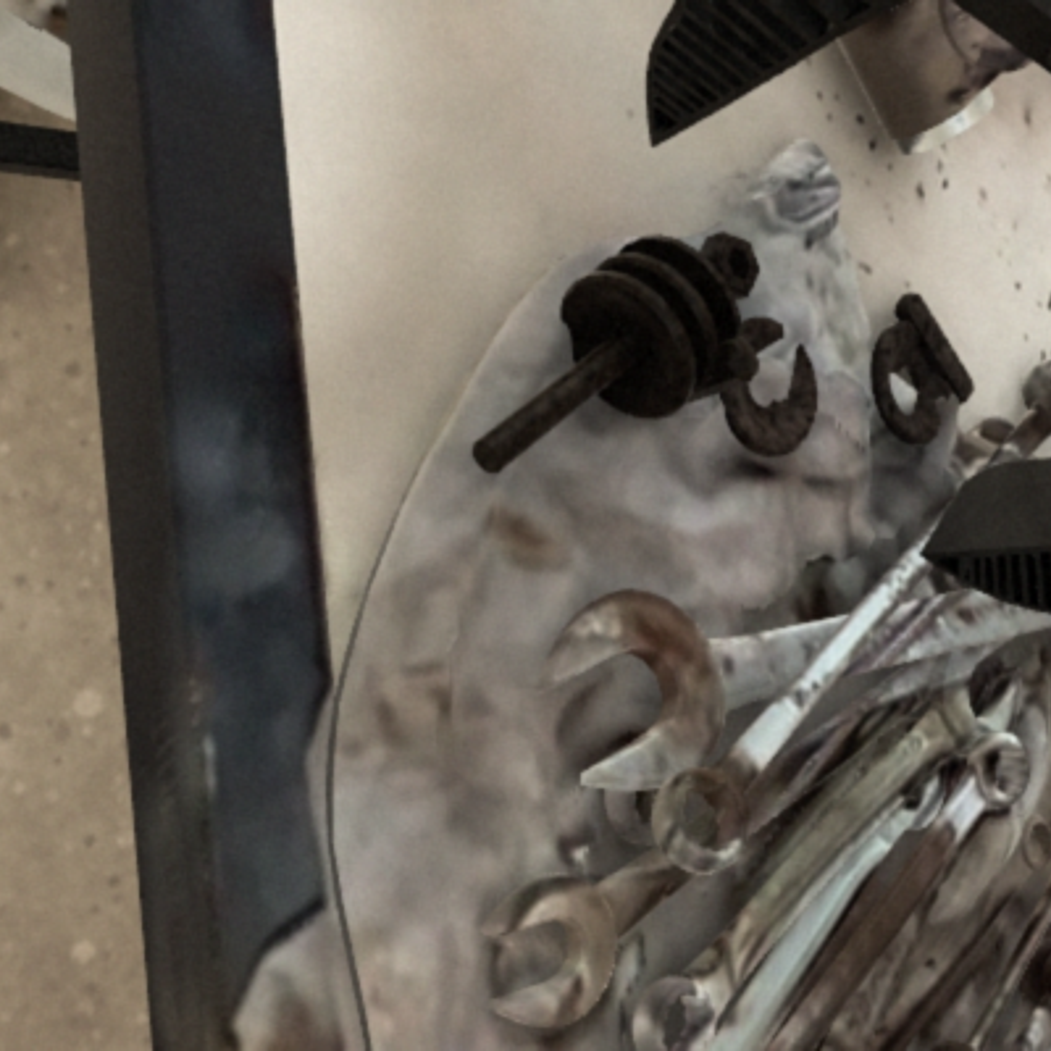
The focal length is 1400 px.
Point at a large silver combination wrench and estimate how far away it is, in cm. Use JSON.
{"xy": [684, 742], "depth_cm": 27.9}
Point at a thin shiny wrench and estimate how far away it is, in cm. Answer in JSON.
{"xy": [881, 603], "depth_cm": 32.3}
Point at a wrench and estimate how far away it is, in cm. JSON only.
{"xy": [771, 910], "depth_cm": 30.0}
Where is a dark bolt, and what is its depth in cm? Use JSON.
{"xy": [666, 308], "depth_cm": 26.4}
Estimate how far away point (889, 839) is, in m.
0.34
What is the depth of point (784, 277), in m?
0.33
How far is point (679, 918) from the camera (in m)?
0.29
